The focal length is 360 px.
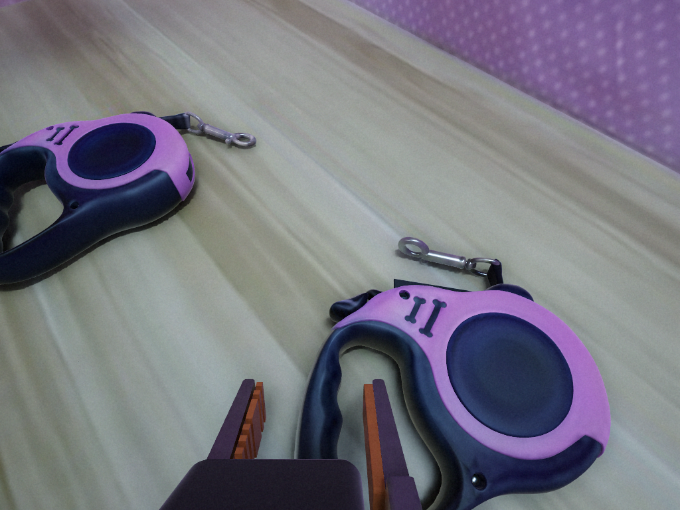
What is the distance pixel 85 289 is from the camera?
19.4cm

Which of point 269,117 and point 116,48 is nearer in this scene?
point 269,117

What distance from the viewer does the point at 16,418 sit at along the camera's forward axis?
0.16 metres

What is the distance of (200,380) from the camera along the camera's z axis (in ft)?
0.55

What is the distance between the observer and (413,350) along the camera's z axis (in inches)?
5.80

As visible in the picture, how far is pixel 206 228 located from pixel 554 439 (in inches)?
7.76

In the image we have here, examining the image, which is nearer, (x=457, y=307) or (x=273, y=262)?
(x=457, y=307)

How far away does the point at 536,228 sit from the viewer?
218mm

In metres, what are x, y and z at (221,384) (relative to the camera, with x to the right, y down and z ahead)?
(-0.055, 0.060, 0.167)

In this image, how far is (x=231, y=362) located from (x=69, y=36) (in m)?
0.36

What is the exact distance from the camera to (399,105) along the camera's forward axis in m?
0.28

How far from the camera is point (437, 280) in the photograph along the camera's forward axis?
19.8cm

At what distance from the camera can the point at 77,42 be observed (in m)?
0.33

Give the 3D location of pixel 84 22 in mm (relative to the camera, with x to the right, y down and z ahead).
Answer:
(-249, -227, 353)

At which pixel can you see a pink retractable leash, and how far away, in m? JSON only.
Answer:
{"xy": [523, 393], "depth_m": 0.137}

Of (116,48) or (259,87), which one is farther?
(116,48)

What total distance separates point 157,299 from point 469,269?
167 mm

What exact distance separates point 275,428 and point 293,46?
317 millimetres
